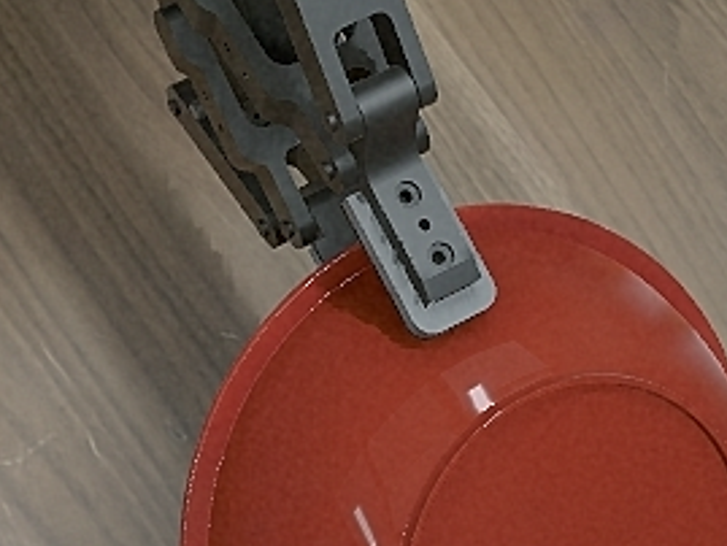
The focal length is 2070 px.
3D distance between the bowl at [487, 471] and the spot at pixel [517, 174]: 197 millimeters
the spot at pixel [517, 174] depth (from camera): 655 millimeters
camera-to-bowl at [487, 471] distance: 474 millimeters
the spot at pixel [474, 193] distance to camera: 650 millimeters
the spot at pixel [333, 458] range from camera: 476 millimeters
camera proximity the spot at pixel [593, 263] vs the spot at pixel [31, 36]: The spot at pixel [593, 263]
